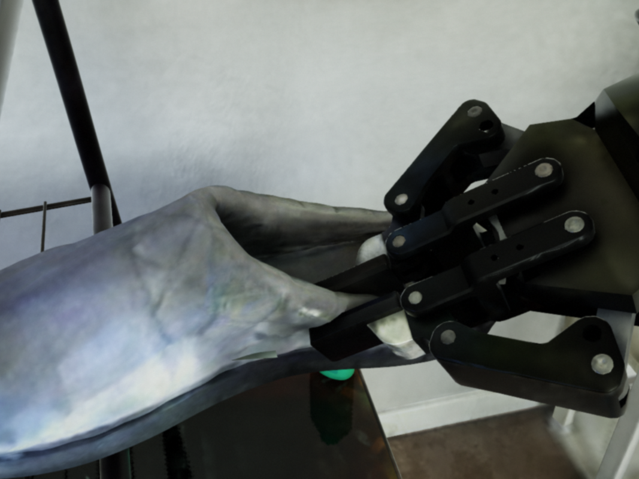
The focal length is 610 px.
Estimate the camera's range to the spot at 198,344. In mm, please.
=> Seen from the camera, the spot at 198,344 lies at a depth of 225 mm.
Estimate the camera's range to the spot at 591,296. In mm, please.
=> Seen from the camera, the spot at 591,296 lies at a depth of 188 mm.
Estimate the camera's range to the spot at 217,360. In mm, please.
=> Seen from the camera, the spot at 217,360 lies at a depth of 236 mm.
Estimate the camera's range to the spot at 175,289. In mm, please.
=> Seen from the camera, the spot at 175,289 lies at a depth of 210 mm.
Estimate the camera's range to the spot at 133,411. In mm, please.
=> Seen from the camera, the spot at 133,411 lies at a depth of 226 mm.
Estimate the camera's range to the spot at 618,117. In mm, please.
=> Seen from the camera, the spot at 618,117 lies at a depth of 188 mm.
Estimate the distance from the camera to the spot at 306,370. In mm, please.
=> As far as I can tell, the spot at 306,370 is 260 mm from the camera.
